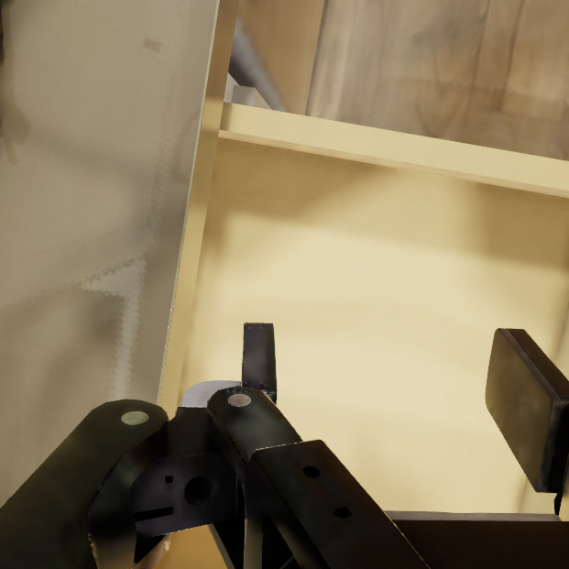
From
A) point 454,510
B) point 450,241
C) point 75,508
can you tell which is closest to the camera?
point 75,508

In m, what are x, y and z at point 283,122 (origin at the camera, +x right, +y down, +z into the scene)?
(0.000, -0.070, 0.292)

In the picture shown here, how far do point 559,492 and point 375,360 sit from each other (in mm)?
269

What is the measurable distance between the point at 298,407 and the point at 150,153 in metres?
0.229

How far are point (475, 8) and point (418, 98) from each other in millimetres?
162

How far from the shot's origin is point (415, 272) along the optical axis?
1.302 ft

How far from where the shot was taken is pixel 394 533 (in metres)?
0.083

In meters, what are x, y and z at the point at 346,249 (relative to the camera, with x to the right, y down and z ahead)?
(0.037, -0.020, 0.397)

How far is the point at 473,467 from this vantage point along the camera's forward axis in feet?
1.355

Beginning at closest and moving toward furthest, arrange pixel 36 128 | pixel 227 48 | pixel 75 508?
pixel 75 508 → pixel 36 128 → pixel 227 48

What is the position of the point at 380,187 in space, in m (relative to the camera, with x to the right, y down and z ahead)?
(0.056, -0.056, 0.390)

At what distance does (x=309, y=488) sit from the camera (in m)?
0.091

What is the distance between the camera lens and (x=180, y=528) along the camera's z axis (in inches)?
4.67

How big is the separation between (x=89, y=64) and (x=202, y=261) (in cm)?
19.1

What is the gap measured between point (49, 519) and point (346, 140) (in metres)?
0.230

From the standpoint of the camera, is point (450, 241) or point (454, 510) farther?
point (454, 510)

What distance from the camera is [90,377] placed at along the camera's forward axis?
9.35 inches

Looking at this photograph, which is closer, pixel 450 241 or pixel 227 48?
pixel 227 48

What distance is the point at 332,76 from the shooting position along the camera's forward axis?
3.604 feet

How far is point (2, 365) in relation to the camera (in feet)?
0.783

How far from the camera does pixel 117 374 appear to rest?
0.237 meters

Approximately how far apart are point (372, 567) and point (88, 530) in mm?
37

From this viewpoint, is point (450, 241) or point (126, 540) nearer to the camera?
point (126, 540)
